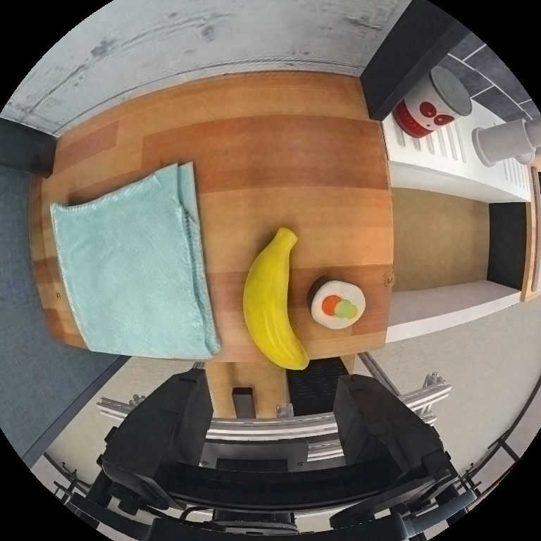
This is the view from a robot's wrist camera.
distance camera the yellow banana at pixel (262, 296) 13.0 cm
distance camera point (65, 335) 16.6 cm
distance camera the light blue towel at pixel (107, 244) 13.8 cm
distance camera point (434, 385) 20.2 cm
distance camera point (336, 322) 13.8 cm
distance camera point (353, 101) 13.1 cm
Say the depth of point (188, 338). 15.4 cm
